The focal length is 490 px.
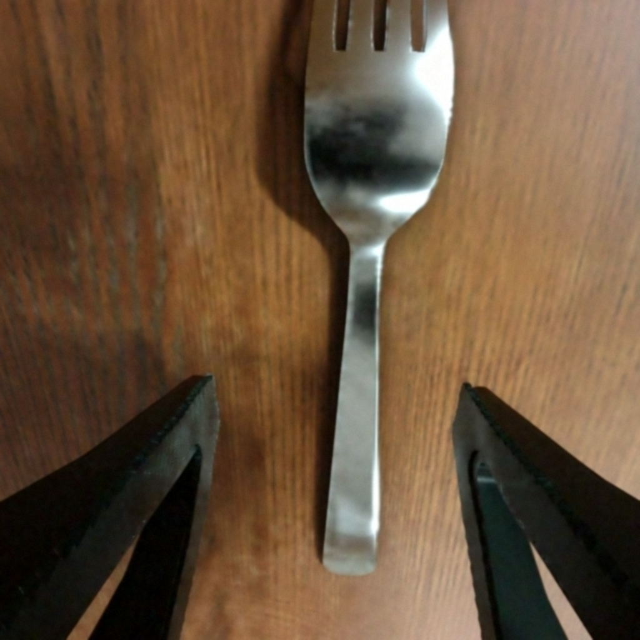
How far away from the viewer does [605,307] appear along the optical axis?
121mm

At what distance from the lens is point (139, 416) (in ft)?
0.25

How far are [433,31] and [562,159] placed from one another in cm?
4.2

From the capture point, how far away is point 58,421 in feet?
0.48

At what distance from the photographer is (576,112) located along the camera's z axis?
0.10m

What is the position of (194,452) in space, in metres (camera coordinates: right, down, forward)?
(-0.022, 0.023, 0.086)

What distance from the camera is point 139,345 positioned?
0.13 m

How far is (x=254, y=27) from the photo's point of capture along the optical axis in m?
0.10

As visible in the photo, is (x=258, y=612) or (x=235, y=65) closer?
(x=235, y=65)

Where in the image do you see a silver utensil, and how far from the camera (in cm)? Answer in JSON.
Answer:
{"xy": [373, 160], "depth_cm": 9.2}

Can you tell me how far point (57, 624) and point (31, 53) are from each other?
109 millimetres

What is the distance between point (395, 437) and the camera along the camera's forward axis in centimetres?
14.3

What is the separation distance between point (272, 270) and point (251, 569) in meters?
0.11

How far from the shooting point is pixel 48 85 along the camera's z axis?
106 millimetres

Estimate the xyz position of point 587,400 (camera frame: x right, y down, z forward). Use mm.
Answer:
(73, 22, 134)

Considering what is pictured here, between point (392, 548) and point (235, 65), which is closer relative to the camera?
point (235, 65)

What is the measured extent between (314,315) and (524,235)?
0.05 meters

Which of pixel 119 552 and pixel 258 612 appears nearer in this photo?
pixel 119 552
